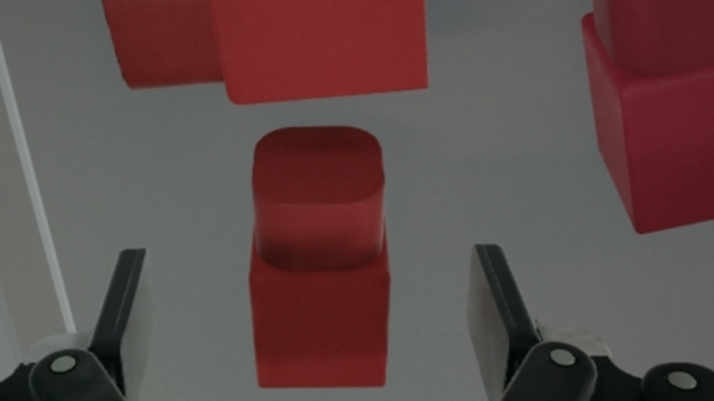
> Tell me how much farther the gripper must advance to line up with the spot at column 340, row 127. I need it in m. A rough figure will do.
0.01 meters ahead.
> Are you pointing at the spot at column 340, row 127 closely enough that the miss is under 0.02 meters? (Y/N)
N
